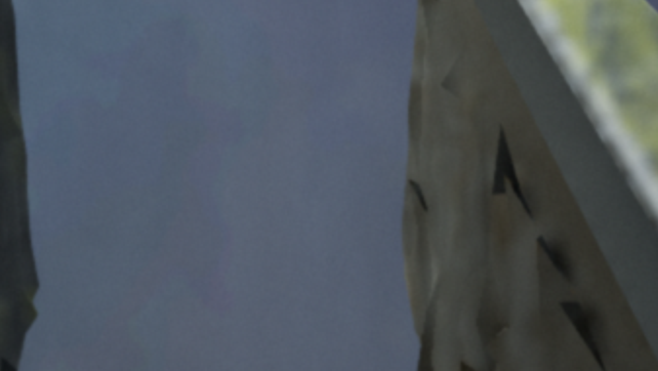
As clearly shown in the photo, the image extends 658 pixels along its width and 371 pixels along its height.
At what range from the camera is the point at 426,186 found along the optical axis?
72 millimetres

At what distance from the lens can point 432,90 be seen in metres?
0.068

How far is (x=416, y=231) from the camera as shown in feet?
0.246

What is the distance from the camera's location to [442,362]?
2.64 inches

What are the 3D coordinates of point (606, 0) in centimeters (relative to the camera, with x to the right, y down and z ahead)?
(1.2, -0.8, 5.7)

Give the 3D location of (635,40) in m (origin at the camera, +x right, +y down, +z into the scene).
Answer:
(0.012, -0.006, 0.053)

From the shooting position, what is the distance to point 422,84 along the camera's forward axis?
0.071 m

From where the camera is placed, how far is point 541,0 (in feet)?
0.188

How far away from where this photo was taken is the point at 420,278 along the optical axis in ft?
0.244

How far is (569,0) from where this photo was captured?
5.7cm

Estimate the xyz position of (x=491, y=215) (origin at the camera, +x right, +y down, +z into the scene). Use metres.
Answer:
(0.007, 0.001, 0.056)

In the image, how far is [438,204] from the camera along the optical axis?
6.7cm
